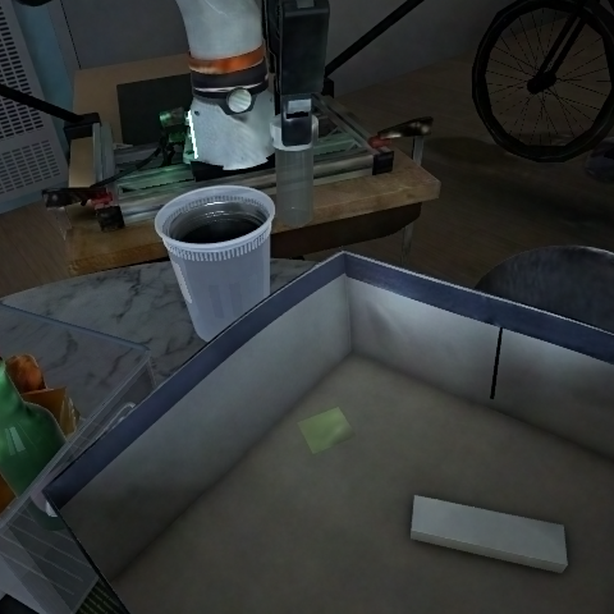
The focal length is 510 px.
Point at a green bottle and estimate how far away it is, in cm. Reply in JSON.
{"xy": [15, 443], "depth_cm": 33.0}
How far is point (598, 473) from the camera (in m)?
0.370
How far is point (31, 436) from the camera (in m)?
0.334
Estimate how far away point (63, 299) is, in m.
0.634
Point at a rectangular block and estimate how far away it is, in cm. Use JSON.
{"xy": [450, 522], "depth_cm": 34.9}
